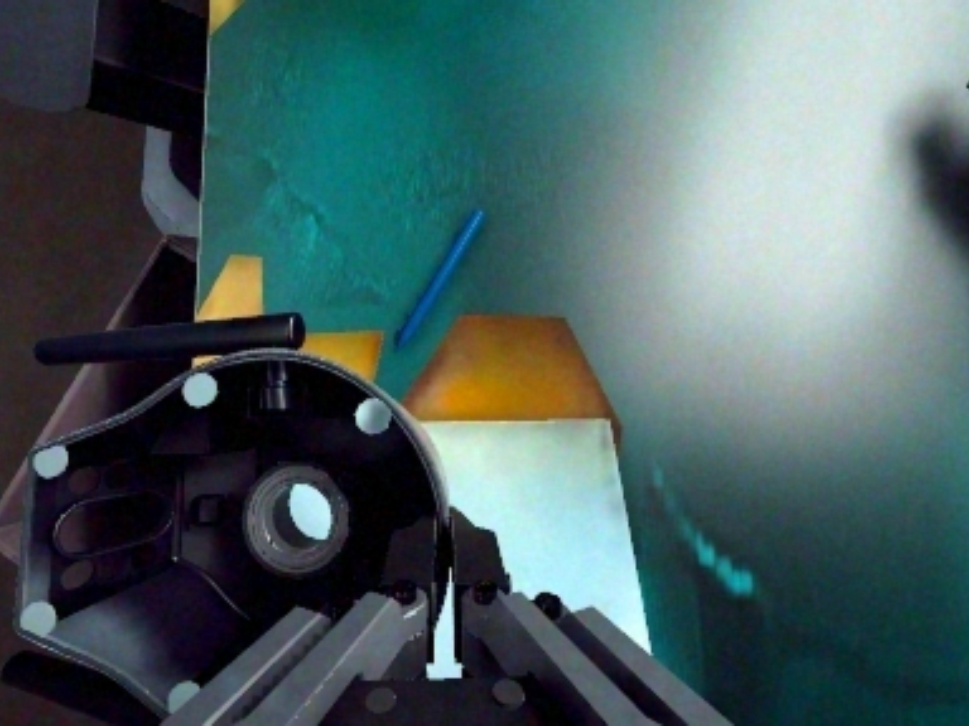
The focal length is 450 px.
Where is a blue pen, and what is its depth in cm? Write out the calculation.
Location: (422, 313)
Edge pixels: (396, 350), (480, 211)
Apparent size = √((480 − 396)² + (350 − 211)²) = 162 px
Actual size ≈ 10.6 cm
Distance from the camera = focal length × actual size ÷ apparent size = 450 × 10.6 ÷ 162 = 29.4 cm
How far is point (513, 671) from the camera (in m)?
0.081
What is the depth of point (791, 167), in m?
0.287
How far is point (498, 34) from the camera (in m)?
0.314
